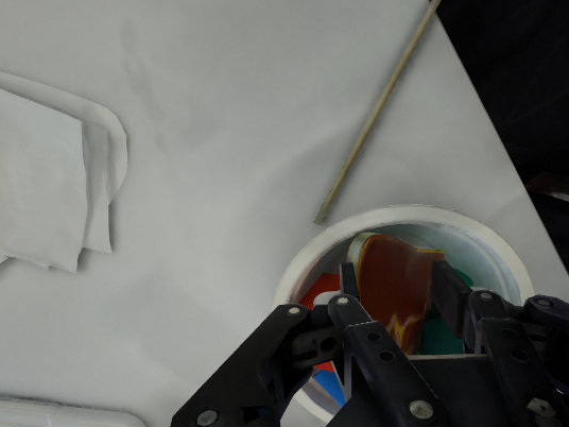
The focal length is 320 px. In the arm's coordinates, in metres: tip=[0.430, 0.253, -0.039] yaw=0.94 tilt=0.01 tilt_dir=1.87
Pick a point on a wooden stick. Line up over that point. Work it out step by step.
Wooden stick: pixel (425, 20)
Going straight down, the gripper lands at: (387, 267)
Offset right in the picture ≈ 0.028 m
Offset up in the picture ≈ 0.133 m
Picture right, in the arm's axes = (cos(yaw), sin(yaw)) = (cos(0.94), sin(0.94)) = (0.590, 0.808)
Picture up, in the arm's axes = (-sin(yaw), cos(yaw)) = (-0.808, 0.590)
Move = offset right * picture right + offset up * picture up = 0.028 * (0.590, 0.808) + 0.133 * (-0.808, 0.590) = (-0.091, 0.101) m
Target = tip + move = (0.430, 0.253) + (-0.091, 0.101) = (0.339, 0.354) m
Distance to move = sqrt((-0.091)^2 + 0.101^2) = 0.136 m
Lined up to begin with (within 0.02 m)? 0.136 >= 0.02, so no
